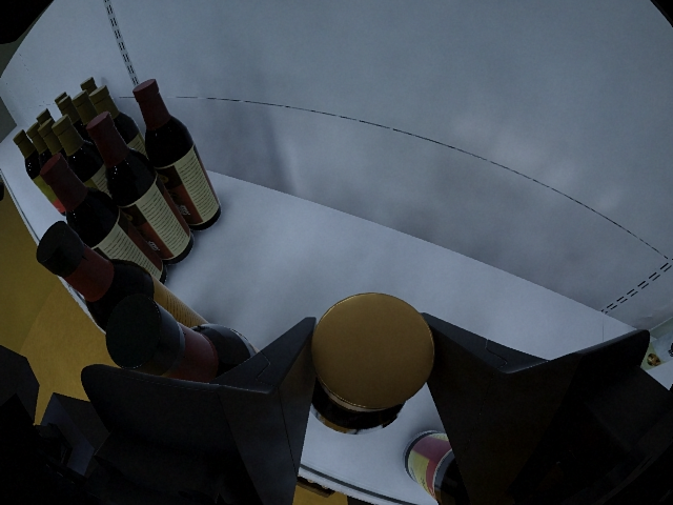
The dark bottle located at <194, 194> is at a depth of 362 mm.
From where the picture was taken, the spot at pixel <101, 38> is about 285 mm away.
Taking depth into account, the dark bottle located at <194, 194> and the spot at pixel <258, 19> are 246 mm apart.
